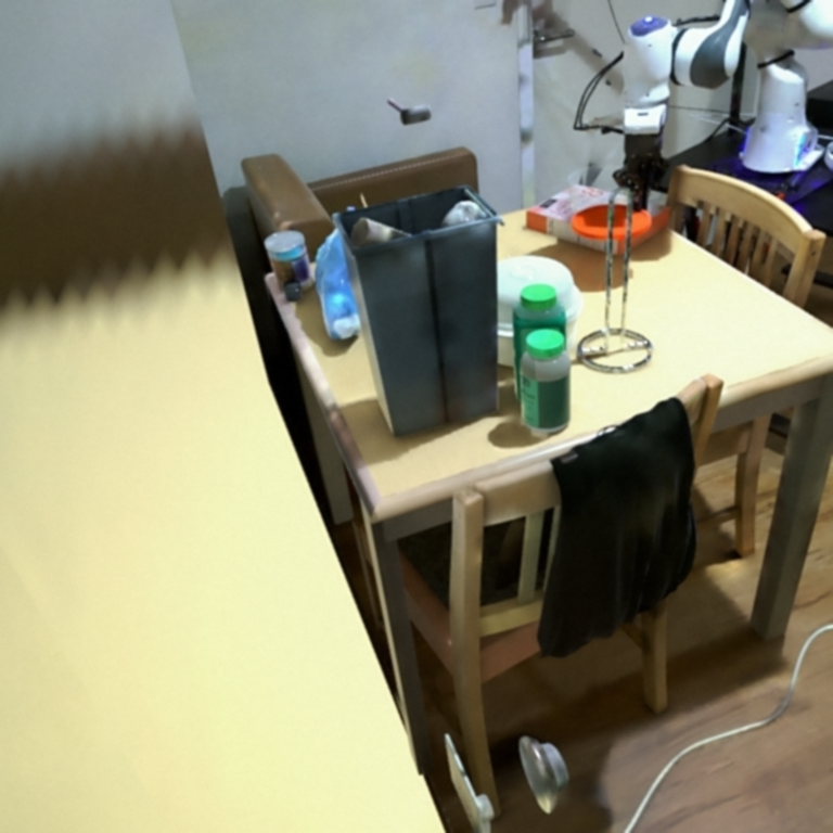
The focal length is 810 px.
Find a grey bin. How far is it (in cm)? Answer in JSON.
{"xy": [406, 305], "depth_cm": 120.1}
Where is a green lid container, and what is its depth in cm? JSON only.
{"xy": [540, 355], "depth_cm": 124.0}
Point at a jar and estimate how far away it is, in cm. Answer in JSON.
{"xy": [295, 254], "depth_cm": 176.8}
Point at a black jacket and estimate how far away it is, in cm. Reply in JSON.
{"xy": [629, 571], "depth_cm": 122.8}
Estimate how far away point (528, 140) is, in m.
2.777
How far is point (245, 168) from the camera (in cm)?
235.0
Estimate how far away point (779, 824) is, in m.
1.539
